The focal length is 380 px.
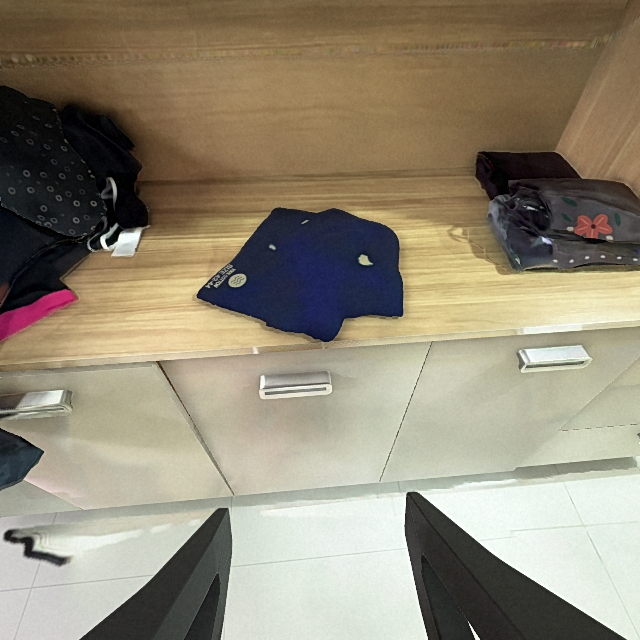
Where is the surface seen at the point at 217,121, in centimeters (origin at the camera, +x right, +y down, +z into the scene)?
(-19.4, -37.5, 71.1)

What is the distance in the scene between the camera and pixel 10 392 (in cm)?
52.5

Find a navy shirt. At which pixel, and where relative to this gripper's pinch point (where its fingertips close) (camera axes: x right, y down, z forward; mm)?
(316, 261), offset (-5, -148, 496)

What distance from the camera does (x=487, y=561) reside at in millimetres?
67

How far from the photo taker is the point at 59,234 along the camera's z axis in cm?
59.8

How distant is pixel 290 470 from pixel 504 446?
1.698ft

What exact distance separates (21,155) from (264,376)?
1.570 feet

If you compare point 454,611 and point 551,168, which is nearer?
point 454,611

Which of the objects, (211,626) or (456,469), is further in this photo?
(456,469)

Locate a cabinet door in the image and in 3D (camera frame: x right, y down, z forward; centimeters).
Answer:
(142,425), at (-30.2, 17.9, 63.9)

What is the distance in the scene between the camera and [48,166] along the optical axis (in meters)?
0.577

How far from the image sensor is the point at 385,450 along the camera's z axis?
85.8 cm

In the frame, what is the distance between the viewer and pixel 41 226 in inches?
22.72

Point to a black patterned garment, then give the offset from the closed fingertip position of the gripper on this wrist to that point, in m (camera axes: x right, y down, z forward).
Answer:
(31, 137), offset (-0.433, -0.329, 0.462)

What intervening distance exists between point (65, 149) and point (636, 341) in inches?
38.03

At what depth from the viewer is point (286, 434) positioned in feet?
2.446

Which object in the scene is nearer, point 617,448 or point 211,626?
point 211,626

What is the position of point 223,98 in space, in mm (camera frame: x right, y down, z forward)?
(-175, -402, 682)

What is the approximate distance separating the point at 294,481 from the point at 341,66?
917mm

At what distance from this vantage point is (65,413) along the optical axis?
1.752ft
